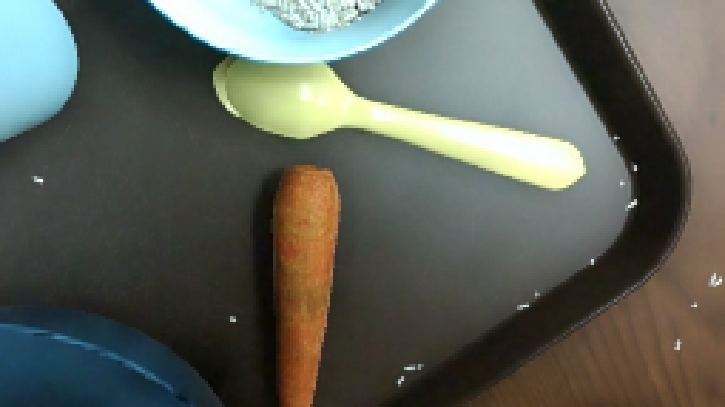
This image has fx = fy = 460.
**how far away is the pale yellow spoon seen at <305, 115> from the spot at pixel <376, 78>**
~0.034 meters

**distance camera the spot at pixel <697, 257>**
~0.244 meters

**Estimate the camera's range to the pale yellow spoon seen at <305, 115>.**
~0.180 meters

